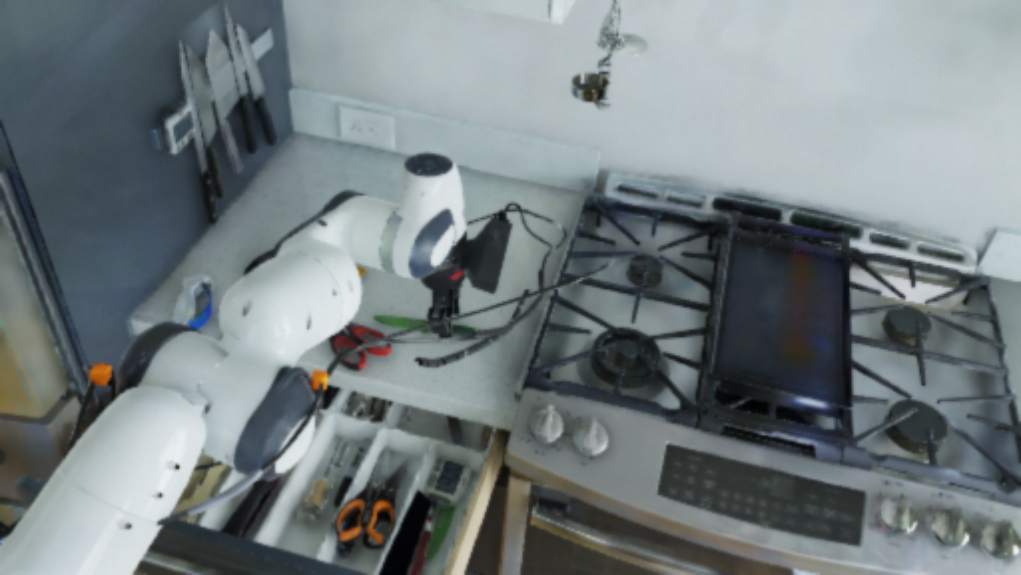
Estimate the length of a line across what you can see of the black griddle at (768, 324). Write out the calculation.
True size ~ 22.2 cm
Edge pixels: (716, 316), (851, 337)
Size in the image = sqrt((851 - 716)**2 + (337 - 316)**2) = 137 px
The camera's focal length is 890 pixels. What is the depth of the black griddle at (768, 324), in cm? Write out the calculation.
Distance from the camera = focal length * true size / size in the image = 890 * 22.2 / 137 = 144.2 cm
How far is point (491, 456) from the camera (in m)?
1.419
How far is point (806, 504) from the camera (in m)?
1.295
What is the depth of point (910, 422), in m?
1.421
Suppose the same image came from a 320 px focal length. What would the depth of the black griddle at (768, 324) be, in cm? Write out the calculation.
Distance from the camera = focal length * true size / size in the image = 320 * 22.2 / 137 = 51.9 cm
